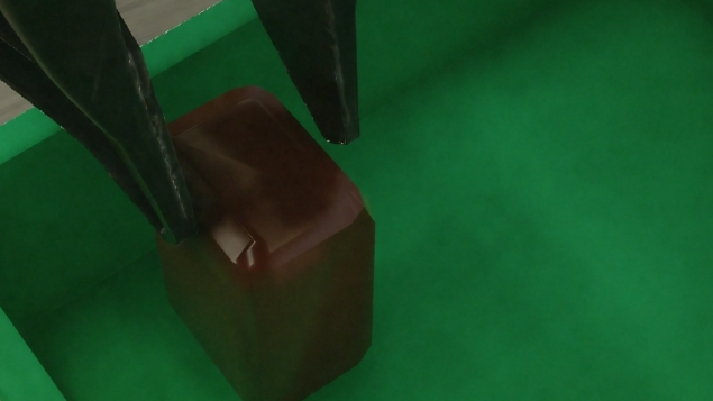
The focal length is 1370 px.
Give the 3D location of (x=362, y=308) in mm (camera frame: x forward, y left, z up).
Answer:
(326, -1, -26)

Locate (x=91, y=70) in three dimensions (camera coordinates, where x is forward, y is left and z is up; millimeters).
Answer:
(247, 48, 23)

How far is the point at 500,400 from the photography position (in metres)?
0.348

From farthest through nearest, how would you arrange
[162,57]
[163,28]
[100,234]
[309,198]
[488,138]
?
1. [163,28]
2. [488,138]
3. [100,234]
4. [162,57]
5. [309,198]

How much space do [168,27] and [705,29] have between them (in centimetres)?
16.5

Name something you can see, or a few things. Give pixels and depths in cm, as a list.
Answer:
- dark reddish-brown block (285,242): 29.3 cm

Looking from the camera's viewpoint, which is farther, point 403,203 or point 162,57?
point 403,203

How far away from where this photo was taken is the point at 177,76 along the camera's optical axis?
343 mm

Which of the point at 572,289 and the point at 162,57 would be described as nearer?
the point at 162,57

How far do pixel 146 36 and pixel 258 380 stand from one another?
14.7 cm

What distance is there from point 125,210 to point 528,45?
0.443 feet

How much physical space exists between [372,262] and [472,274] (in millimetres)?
61

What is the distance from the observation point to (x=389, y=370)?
355 millimetres

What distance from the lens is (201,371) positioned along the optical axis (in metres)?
0.357

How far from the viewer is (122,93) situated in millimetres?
256

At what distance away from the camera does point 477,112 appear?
403 millimetres

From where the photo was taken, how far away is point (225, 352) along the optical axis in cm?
32.9

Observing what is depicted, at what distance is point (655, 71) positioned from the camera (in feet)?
1.342
